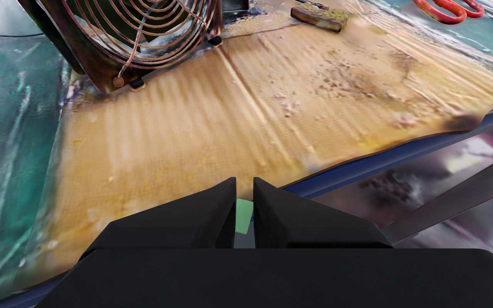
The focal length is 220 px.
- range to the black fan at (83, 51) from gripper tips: 5.3 inches.
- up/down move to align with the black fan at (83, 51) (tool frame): Up by 2.7 inches.
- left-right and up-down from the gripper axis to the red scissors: Right by 8.6 inches, up by 4.3 inches.
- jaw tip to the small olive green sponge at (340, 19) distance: 9.0 inches.
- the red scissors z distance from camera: 9.9 inches.
